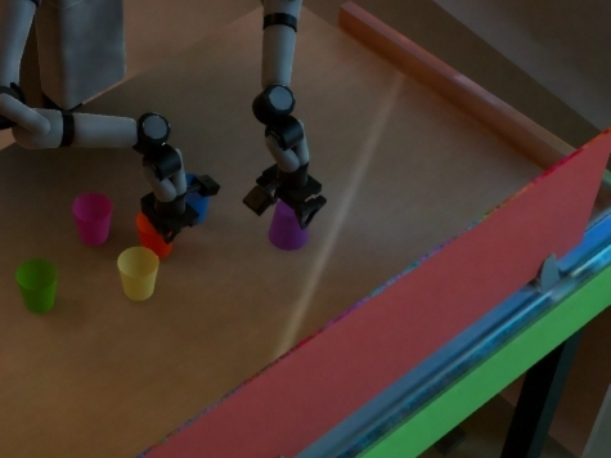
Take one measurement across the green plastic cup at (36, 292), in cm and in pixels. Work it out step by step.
True span ≈ 10.2 cm
Opposite edges: (36, 258), (36, 312)
Span in pixels = 312 - 258 = 54 px
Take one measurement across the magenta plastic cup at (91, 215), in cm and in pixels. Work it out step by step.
True span ≈ 10.4 cm
Opposite edges: (91, 192), (91, 245)
Span in pixels = 245 - 192 = 53 px
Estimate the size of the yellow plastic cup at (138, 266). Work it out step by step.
True span ≈ 10.2 cm
Opposite edges: (138, 247), (138, 300)
Span in pixels = 300 - 247 = 53 px
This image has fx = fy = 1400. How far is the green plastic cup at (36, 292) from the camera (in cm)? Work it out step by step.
Distance = focal length * true span / span in pixels = 1400 * 10.2 / 54 = 264.4 cm
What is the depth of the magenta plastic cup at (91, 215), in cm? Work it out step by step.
Distance = focal length * true span / span in pixels = 1400 * 10.4 / 53 = 274.7 cm
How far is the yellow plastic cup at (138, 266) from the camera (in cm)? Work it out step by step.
Distance = focal length * true span / span in pixels = 1400 * 10.2 / 53 = 269.4 cm
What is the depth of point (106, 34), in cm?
277.6
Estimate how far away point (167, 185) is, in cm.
255.6
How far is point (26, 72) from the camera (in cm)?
297.6
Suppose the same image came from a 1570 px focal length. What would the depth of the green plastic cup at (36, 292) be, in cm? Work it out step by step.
Distance = focal length * true span / span in pixels = 1570 * 10.2 / 54 = 296.6 cm
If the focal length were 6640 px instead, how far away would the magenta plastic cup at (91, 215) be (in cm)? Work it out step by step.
Distance = focal length * true span / span in pixels = 6640 * 10.4 / 53 = 1302.9 cm
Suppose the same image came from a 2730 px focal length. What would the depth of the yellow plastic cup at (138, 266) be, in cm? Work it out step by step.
Distance = focal length * true span / span in pixels = 2730 * 10.2 / 53 = 525.4 cm
